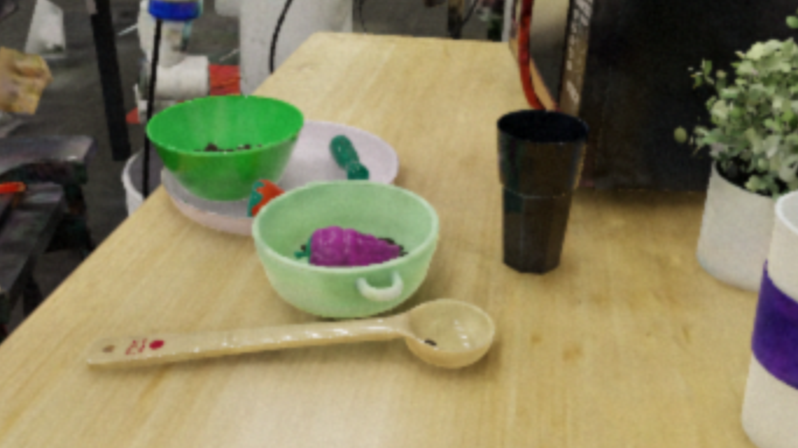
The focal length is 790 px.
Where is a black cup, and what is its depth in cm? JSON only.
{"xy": [544, 145], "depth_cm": 62.5}
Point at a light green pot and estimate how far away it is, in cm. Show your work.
Location: (271, 225)
Endpoints: (256, 248), (436, 248)
Apparent size = 436 - 256 = 180 px
Physical size ≈ 14.2 cm
Distance from the camera = focal length * physical size / apparent size = 790 * 14.2 / 180 = 62.3 cm
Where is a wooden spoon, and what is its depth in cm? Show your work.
Location: (458, 337)
Endpoints: (119, 336), (494, 331)
Apparent size = sqrt((494 - 119)^2 + (336 - 331)^2) = 375 px
Physical size ≈ 28.1 cm
Distance from the camera = focal length * physical size / apparent size = 790 * 28.1 / 375 = 59.2 cm
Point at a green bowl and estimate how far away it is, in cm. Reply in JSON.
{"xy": [236, 113], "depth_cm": 87.8}
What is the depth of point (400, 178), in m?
0.863
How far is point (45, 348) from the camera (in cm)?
59.2
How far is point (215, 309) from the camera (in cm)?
64.0
